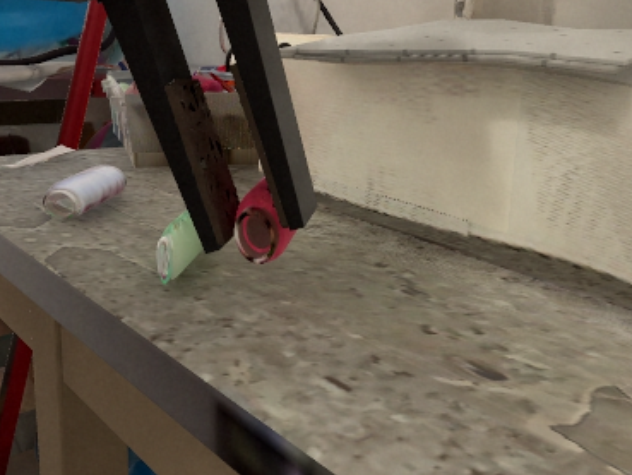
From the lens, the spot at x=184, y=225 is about twenty-six centimetres away.
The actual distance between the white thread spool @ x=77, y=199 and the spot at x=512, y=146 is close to nineteen centimetres.
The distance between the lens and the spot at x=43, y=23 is eighty-three centimetres.
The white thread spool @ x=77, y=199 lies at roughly thirty-three centimetres from the camera.
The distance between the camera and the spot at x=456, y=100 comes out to twenty-nine centimetres.
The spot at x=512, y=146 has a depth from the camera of twenty-seven centimetres.
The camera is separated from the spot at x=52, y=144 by eighty-seven centimetres.
